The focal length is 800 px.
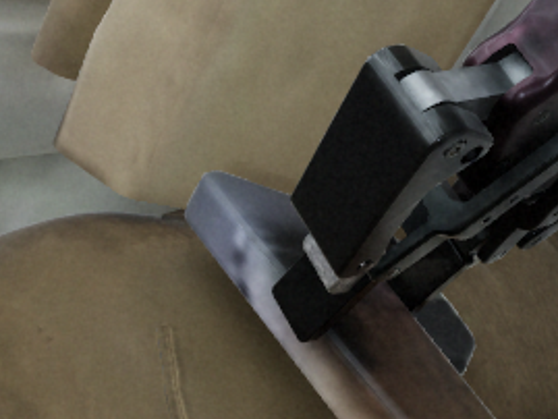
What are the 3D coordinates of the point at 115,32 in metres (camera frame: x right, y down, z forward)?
(-0.064, -0.069, 0.318)

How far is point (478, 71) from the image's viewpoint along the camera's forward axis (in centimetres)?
18.3

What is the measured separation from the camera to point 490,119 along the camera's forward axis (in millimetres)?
188

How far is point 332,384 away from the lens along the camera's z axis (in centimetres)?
24.8

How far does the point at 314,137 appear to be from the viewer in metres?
0.34

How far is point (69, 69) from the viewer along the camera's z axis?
40.8 cm

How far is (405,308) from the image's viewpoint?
0.28 metres

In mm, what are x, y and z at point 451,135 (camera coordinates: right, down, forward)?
(36, -15, 165)

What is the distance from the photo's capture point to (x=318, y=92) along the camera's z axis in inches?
12.95

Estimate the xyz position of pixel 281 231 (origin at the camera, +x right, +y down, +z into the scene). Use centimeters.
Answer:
(0.1, 0.8, 28.0)

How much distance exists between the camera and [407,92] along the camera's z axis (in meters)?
0.17

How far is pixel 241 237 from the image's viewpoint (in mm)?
274
